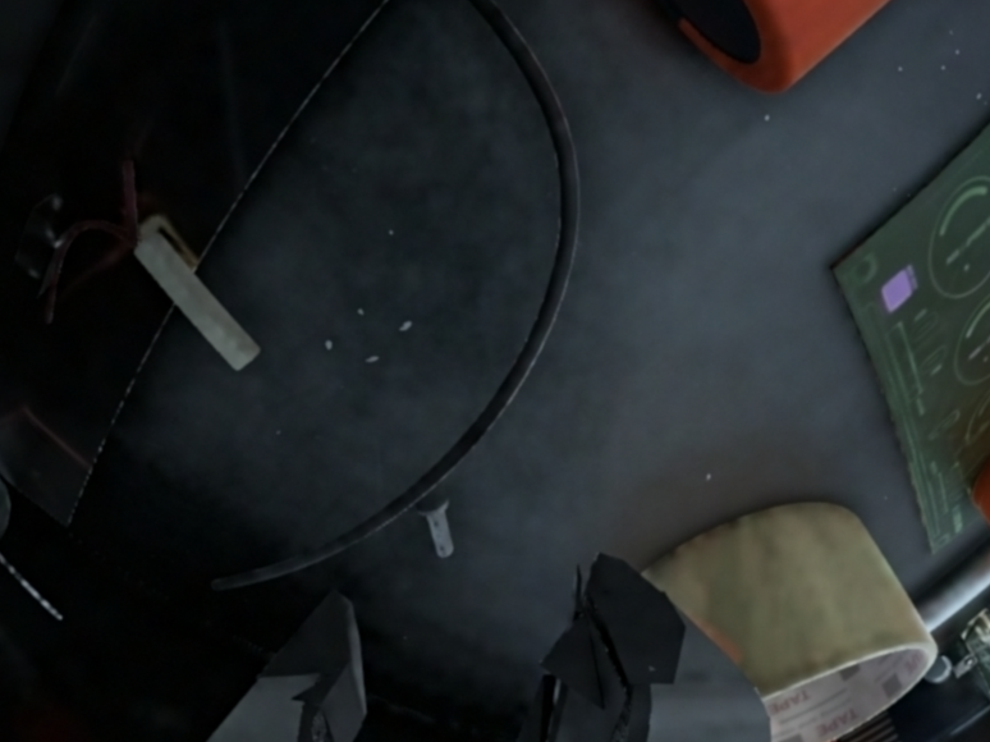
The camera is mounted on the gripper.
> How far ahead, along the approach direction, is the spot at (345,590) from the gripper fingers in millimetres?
35 millimetres
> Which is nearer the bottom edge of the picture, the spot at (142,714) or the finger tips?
the spot at (142,714)
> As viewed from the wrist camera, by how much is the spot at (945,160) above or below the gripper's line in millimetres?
up 92 millimetres
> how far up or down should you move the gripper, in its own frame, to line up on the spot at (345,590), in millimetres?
down 31 millimetres
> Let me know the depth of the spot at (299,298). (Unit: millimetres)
104 millimetres
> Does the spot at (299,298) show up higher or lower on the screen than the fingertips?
higher
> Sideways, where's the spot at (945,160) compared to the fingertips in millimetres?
right 107 millimetres
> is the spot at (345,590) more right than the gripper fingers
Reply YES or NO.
NO
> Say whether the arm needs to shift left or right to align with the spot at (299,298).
left
